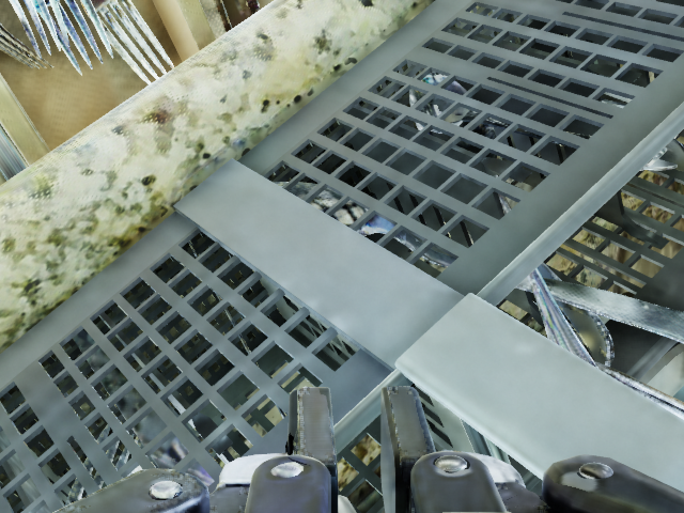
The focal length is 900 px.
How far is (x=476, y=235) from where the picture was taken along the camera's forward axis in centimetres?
35.6

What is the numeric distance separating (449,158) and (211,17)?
0.608 ft

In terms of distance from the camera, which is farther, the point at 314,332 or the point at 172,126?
the point at 314,332

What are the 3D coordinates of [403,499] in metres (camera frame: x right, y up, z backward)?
(0.010, -0.039, -0.145)

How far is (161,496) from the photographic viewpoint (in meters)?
0.128

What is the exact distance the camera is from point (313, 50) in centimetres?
36.9

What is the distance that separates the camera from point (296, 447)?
0.154 meters

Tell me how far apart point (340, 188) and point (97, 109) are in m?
0.171

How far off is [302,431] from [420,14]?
27.4 centimetres

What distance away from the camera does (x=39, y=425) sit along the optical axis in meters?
0.300

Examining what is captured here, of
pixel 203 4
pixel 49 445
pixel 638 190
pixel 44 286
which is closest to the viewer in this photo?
pixel 44 286

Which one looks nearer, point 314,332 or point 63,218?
point 63,218

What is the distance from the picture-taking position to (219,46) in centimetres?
36.4

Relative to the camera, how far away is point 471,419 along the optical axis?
0.754 ft

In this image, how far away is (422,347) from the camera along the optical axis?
249 mm

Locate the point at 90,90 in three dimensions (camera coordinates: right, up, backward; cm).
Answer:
(-12.2, 8.1, -43.4)

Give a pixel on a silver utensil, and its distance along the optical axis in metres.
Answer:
(633, 309), 0.337 metres

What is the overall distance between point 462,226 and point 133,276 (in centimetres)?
13.0
